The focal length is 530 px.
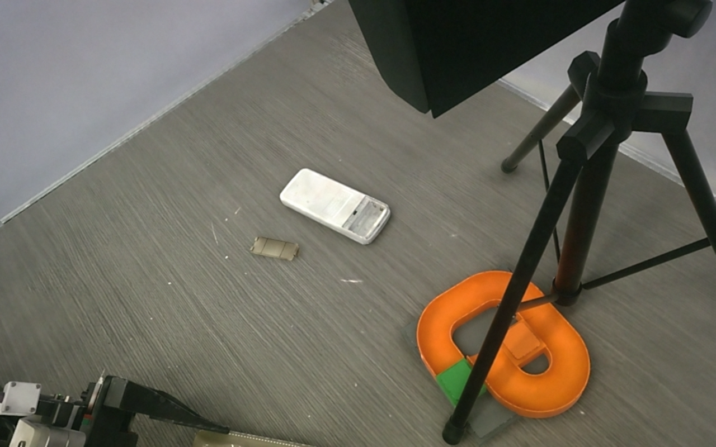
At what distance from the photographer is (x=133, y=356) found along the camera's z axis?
0.580 metres

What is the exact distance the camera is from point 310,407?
0.511m

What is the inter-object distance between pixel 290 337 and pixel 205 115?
1.278 feet

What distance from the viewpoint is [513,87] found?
2.384 ft

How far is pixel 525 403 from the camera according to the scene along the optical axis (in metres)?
0.458

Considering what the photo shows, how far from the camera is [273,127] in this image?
0.737 metres

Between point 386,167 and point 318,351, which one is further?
point 386,167

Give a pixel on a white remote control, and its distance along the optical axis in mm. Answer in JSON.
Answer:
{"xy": [348, 212], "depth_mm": 609}

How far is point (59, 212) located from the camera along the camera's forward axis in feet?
2.388

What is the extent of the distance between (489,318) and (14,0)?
2.286 ft

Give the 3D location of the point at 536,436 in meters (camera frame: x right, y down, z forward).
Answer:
(0.154, 0.185, 0.458)

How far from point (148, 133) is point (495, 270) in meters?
0.544

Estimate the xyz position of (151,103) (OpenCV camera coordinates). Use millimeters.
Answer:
(-342, -199, 877)

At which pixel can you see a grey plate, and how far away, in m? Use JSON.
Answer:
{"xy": [485, 419], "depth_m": 0.460}

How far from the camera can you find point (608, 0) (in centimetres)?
20.6

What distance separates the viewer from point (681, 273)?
1.678 feet

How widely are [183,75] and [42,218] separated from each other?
322mm

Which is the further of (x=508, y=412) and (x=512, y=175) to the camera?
(x=512, y=175)

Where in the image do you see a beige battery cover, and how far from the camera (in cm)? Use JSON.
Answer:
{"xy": [281, 250], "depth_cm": 61.7}

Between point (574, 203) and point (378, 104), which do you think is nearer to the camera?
point (574, 203)
